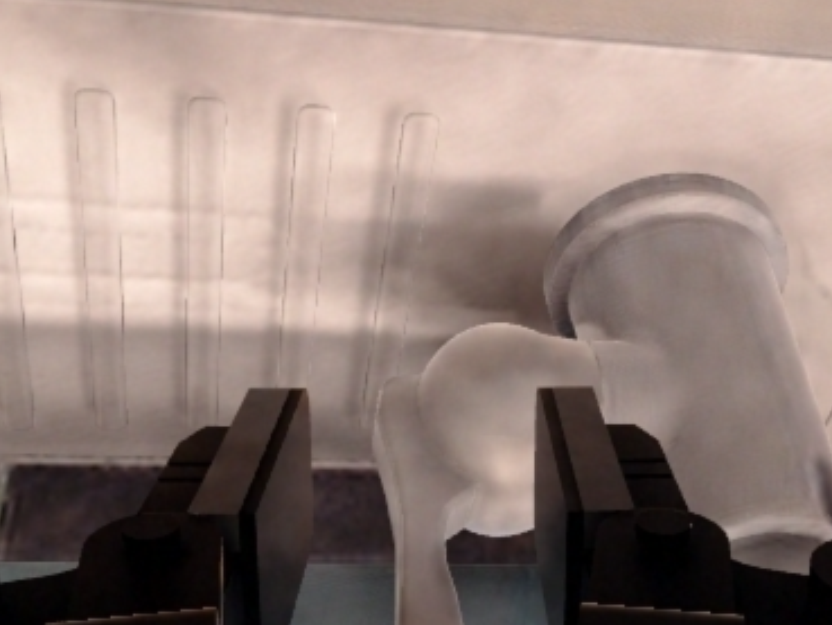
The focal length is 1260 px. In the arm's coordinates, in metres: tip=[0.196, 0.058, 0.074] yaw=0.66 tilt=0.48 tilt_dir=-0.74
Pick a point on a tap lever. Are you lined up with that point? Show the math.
Tap lever: pixel (431, 447)
Going straight down, the gripper lands at: (387, 76)
Offset right in the picture ≈ 0.003 m
Offset up in the picture ≈ -0.038 m
Picture right, in the arm's axes = (cos(yaw), sin(yaw)) = (cos(0.66), sin(0.66)) = (0.790, 0.613)
Picture up, in the arm's axes = (-sin(yaw), cos(yaw)) = (-0.613, 0.790)
Move = offset right × picture right + offset up × picture up = 0.003 × (0.790, 0.613) + (-0.038) × (-0.613, 0.790) = (0.026, -0.028) m
Goal = tip + move = (0.196, 0.058) + (0.026, -0.028) = (0.222, 0.030) m
Length of the move = √(0.026² + (-0.028)²) = 0.038 m
Lined up (within 0.02 m)? 0.038 ≥ 0.02, so no
